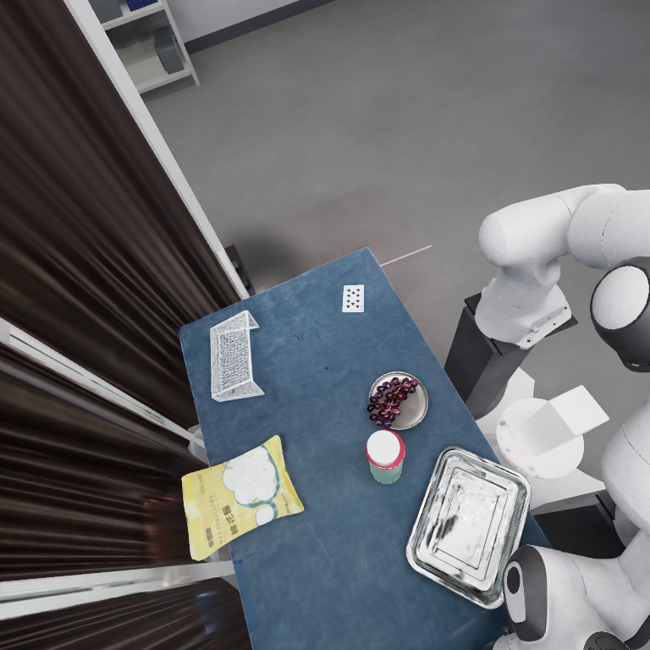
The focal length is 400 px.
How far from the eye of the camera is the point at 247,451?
0.933 m

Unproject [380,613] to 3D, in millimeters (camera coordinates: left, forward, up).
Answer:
(-104, 755, -542)

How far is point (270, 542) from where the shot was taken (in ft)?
2.743

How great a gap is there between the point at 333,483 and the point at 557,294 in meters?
0.665

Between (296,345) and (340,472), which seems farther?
(296,345)

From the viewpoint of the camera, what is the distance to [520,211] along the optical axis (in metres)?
0.667

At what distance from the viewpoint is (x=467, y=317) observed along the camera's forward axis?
1036 mm

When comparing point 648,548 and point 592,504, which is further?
point 592,504

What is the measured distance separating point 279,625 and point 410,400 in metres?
0.517

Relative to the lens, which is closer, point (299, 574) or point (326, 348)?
point (299, 574)

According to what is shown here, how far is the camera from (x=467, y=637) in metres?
0.721

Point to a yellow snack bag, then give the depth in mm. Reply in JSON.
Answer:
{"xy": [211, 505], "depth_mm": 850}

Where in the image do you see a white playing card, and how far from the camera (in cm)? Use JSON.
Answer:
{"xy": [351, 294], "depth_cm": 109.4}

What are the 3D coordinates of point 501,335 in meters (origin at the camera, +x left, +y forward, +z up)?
(-0.419, 0.952, -0.025)

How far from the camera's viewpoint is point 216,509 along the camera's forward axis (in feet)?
2.767

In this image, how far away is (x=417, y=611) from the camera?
2.455 feet

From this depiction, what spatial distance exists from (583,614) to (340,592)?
450 mm

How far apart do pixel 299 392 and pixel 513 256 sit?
564mm

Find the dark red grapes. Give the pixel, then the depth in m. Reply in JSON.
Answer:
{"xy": [386, 415], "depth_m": 0.891}

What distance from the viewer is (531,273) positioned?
0.728 metres

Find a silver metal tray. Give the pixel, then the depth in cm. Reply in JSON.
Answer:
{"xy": [483, 492], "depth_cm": 82.5}
